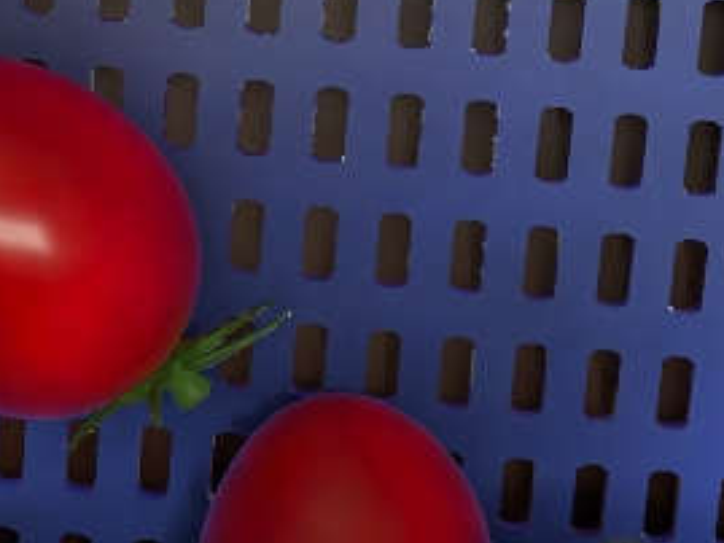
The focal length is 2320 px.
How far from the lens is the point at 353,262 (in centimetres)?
23.1

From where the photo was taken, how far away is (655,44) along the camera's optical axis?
0.228 meters

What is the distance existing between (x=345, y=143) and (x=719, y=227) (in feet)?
0.125

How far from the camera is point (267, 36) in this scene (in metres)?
0.227

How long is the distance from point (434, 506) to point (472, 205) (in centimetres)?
3.3

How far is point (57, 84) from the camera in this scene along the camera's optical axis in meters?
0.210

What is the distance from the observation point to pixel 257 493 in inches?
8.42

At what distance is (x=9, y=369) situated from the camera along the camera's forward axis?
0.206 m

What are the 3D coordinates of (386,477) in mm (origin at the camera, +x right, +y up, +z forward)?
(2, -19, 212)

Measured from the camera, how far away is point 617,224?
0.230m

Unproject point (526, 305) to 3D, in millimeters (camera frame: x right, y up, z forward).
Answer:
(16, -3, 232)

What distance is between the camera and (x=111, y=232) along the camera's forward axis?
20.5cm

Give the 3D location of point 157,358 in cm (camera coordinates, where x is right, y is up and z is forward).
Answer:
(-1.9, -0.8, 21.4)

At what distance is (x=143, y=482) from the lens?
0.810 feet
